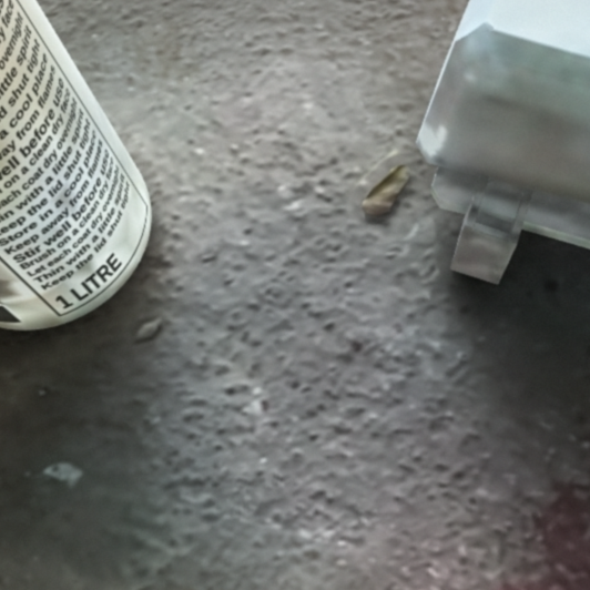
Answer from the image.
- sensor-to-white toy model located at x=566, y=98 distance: 28.6 cm
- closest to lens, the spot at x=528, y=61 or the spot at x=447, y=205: the spot at x=528, y=61
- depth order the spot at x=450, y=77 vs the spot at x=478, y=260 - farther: the spot at x=478, y=260
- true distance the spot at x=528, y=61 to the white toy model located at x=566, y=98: 1.8 cm
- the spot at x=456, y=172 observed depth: 34.8 cm
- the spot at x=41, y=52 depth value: 30.3 cm
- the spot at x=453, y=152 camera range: 33.5 cm
